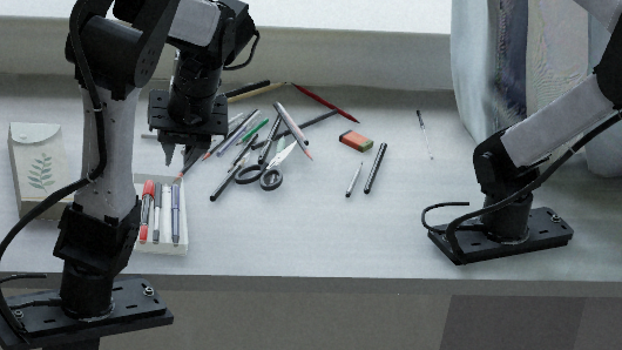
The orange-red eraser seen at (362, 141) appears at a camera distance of 11.7 feet.
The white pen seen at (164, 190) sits 11.0 feet from the camera.
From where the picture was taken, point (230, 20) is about 10.2 feet away.
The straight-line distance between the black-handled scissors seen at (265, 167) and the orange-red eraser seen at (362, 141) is 0.6 feet.
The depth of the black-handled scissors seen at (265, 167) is 11.3 feet.
